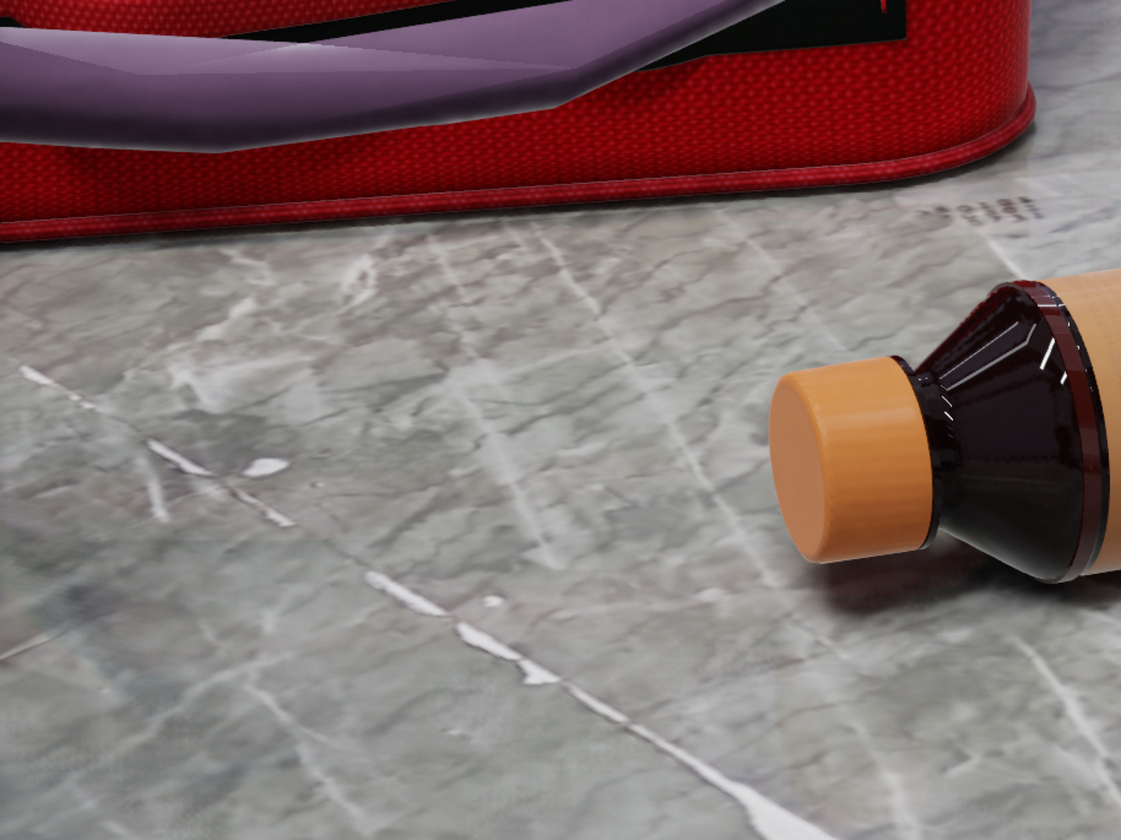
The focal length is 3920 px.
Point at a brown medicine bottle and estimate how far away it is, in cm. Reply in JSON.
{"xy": [1117, 465], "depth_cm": 54.9}
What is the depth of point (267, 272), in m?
0.693
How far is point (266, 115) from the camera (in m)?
0.247
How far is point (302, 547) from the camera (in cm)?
59.2
